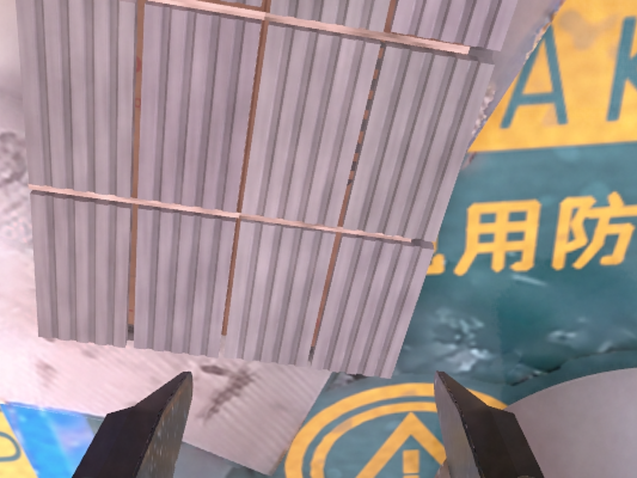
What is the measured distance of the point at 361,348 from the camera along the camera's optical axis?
0.409 meters

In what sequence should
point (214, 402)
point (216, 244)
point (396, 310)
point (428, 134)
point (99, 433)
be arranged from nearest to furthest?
point (99, 433) < point (428, 134) < point (216, 244) < point (396, 310) < point (214, 402)

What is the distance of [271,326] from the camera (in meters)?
0.399

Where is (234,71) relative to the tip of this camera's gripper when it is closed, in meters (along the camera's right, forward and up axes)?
(-0.034, 0.117, 0.107)

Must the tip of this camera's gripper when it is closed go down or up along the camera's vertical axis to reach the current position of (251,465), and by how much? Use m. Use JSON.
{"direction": "down", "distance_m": 0.113}

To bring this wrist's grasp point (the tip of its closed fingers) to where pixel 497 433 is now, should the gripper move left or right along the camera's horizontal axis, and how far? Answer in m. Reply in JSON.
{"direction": "right", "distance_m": 0.038}

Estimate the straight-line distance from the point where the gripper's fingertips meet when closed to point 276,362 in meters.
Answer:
0.224

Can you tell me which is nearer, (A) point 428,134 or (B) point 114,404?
(A) point 428,134

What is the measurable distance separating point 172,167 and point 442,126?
0.404 feet

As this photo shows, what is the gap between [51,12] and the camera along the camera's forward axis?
11.71 inches

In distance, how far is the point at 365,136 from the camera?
0.330 meters

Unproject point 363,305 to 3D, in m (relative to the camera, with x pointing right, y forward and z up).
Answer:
(0.024, 0.391, -0.035)

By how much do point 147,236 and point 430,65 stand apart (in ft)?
0.517

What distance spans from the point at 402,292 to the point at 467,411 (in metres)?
0.228

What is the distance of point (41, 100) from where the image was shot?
322 mm

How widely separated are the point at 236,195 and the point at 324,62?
7.8 centimetres

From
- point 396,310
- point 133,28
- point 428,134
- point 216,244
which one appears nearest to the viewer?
point 133,28

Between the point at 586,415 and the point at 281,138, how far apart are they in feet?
0.765

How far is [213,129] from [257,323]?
4.60 inches

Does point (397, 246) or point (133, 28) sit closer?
point (133, 28)

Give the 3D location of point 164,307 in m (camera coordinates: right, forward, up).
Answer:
(-0.081, 0.391, -0.036)

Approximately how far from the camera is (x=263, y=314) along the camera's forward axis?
0.396 meters

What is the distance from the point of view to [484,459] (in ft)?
0.463

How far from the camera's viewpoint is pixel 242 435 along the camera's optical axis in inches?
18.67

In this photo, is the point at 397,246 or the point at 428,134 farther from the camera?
the point at 397,246

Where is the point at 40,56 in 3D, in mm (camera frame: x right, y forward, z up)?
(-115, 310, 76)

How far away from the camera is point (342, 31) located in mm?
304
